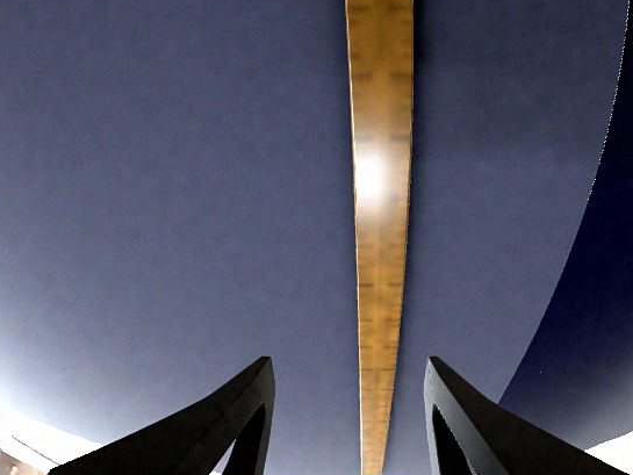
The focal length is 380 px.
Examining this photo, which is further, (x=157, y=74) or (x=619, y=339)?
(x=619, y=339)

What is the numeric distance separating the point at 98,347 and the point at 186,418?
0.26 meters

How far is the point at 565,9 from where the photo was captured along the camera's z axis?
0.10m

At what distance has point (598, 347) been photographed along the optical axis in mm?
215

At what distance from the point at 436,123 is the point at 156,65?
115 mm

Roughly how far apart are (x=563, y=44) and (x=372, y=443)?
327 millimetres

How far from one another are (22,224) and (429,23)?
255 mm

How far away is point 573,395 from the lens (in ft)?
0.84

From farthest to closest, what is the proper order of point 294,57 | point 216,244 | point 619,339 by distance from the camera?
point 619,339, point 216,244, point 294,57

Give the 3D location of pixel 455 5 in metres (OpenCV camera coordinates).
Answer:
(0.048, -0.081, 0.109)

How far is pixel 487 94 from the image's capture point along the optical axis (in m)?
0.13

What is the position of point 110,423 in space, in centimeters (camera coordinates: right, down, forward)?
(-25.5, 22.9, 38.1)

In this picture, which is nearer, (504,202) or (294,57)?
(294,57)

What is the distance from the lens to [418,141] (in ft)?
0.47

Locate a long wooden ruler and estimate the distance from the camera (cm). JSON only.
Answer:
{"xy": [379, 290], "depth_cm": 18.6}

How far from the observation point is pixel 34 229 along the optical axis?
19.6 centimetres

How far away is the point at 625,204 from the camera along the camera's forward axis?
0.15 m

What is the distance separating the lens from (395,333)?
205 mm
